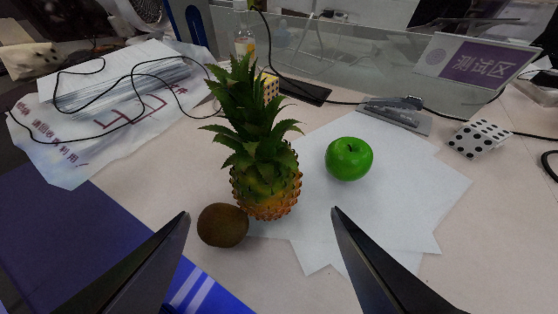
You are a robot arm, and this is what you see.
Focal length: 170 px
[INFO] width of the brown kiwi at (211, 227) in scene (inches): 2.6
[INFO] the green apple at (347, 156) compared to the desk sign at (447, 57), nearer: green apple
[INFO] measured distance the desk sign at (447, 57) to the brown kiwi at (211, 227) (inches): 23.5
